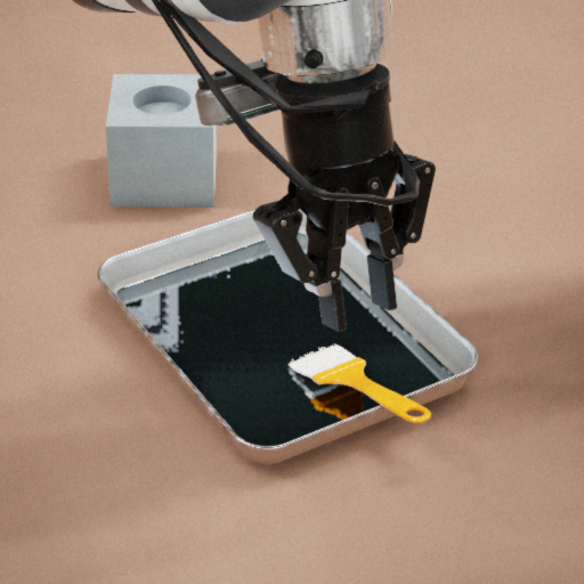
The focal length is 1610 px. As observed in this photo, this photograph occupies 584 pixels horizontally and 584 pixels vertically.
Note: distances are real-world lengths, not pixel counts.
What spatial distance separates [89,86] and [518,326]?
529 millimetres

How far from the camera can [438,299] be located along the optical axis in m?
1.30

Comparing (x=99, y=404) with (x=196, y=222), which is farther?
(x=196, y=222)

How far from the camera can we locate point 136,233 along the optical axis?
1366 millimetres

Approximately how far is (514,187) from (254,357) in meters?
0.34

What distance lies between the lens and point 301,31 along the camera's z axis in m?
1.02

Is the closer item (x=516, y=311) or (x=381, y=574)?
(x=381, y=574)

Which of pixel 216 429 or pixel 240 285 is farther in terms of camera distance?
pixel 240 285

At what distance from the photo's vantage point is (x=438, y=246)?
1358mm

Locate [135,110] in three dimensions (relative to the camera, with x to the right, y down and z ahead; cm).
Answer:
(-13.3, -15.4, 137.1)

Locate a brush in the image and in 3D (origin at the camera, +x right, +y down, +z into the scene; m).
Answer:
[317,365], at (0.019, 0.055, 1.211)

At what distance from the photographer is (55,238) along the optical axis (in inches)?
53.45

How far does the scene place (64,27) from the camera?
166.4 centimetres

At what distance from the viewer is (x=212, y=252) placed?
133.6 centimetres

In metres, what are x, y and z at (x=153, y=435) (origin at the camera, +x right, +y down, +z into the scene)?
(-0.100, 0.103, 1.161)

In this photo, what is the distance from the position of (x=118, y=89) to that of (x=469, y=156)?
32.6cm

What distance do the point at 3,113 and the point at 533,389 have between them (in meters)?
0.60

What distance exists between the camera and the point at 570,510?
110.6 cm
